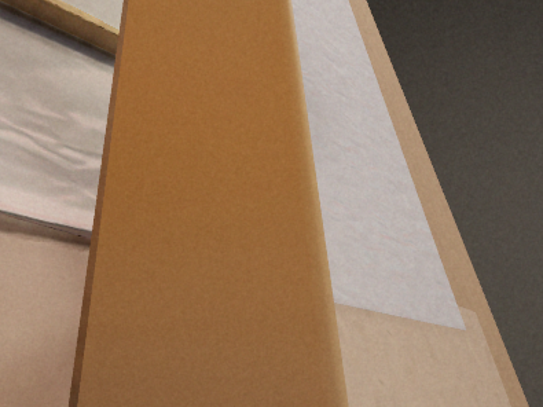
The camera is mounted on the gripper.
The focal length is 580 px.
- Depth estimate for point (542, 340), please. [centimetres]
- about 174.8 centimetres
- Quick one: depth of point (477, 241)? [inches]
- about 77.0 inches
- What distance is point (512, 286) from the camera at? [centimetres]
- about 184.5 centimetres
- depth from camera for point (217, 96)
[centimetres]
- about 4.9 centimetres
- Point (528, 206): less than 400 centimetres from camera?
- yes
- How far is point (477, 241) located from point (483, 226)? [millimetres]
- about 52 millimetres
